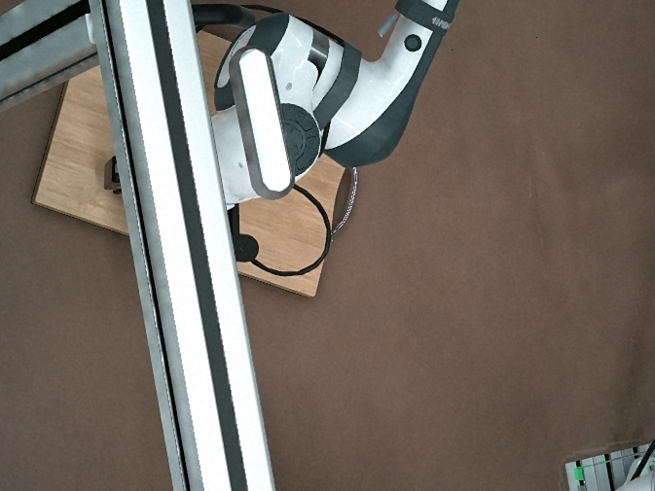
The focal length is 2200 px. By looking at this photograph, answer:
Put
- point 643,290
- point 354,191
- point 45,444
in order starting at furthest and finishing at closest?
point 643,290 > point 354,191 > point 45,444

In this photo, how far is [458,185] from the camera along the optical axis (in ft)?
8.274

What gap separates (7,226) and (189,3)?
121.3 cm

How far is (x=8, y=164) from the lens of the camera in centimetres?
229.2

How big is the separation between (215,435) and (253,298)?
4.296 ft

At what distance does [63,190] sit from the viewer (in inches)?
90.51

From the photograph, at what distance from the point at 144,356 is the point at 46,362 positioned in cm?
10.9

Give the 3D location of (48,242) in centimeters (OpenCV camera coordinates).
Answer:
(-29.2, -0.3, 230.3)

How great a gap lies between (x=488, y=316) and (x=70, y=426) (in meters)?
0.517

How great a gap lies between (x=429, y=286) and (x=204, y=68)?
0.362 meters

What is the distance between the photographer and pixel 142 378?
233.4cm

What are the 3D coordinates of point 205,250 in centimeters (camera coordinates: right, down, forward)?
(-6.1, 0.2, 109.8)

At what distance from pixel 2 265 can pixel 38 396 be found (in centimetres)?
14.0

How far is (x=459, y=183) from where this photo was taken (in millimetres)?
2523

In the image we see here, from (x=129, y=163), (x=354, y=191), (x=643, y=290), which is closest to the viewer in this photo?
(x=129, y=163)

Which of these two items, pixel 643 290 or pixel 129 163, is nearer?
pixel 129 163

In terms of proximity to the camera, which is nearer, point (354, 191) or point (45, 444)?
point (45, 444)

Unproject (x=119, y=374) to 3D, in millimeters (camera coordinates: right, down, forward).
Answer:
(-219, 136, 2323)

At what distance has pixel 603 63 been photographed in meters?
2.625

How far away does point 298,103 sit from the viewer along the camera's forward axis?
202.1 cm

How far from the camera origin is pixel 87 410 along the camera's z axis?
2.304 metres

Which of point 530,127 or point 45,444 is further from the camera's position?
point 530,127

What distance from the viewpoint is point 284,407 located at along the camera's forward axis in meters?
2.403
